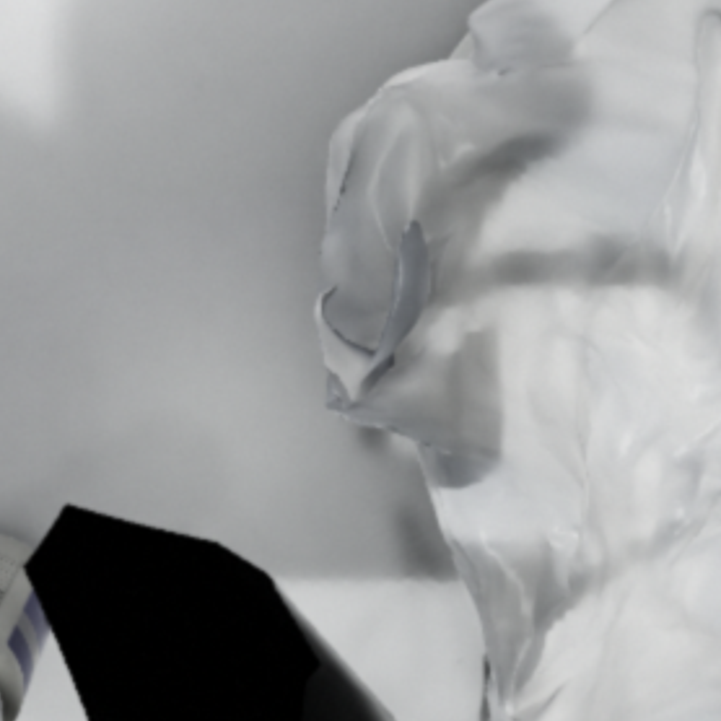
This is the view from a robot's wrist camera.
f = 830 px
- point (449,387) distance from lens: 21 centimetres
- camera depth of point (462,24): 24 centimetres
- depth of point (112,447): 25 centimetres
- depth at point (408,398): 21 centimetres
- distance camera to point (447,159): 21 centimetres
